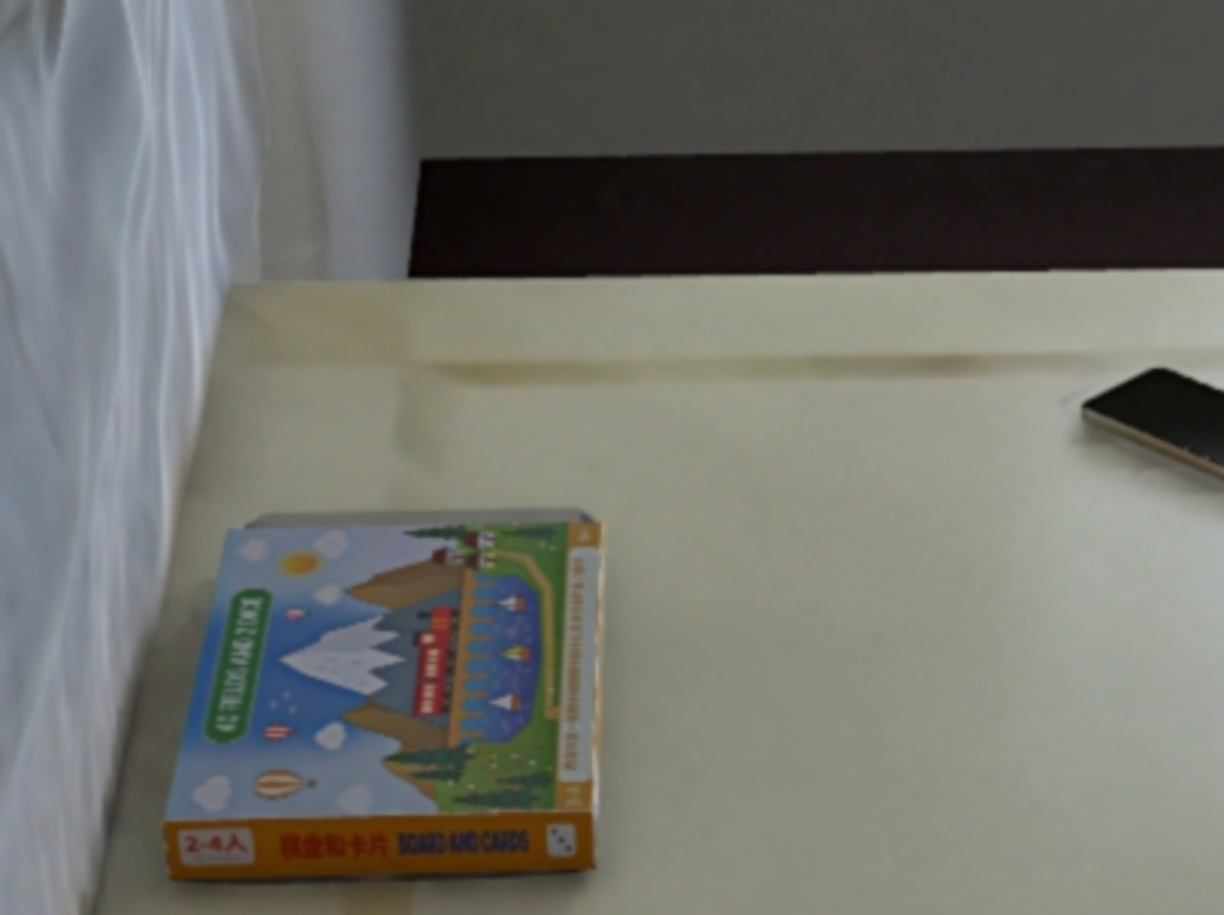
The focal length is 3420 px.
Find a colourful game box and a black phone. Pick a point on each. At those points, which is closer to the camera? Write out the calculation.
Colourful game box: pixel (352, 753), depth ≈ 166.0 cm
Black phone: pixel (1186, 415), depth ≈ 204.6 cm
Compare the depths: 166.0 < 204.6
Closer: colourful game box
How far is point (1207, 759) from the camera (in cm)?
174.4
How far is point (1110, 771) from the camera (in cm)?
173.2
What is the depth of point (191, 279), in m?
2.039
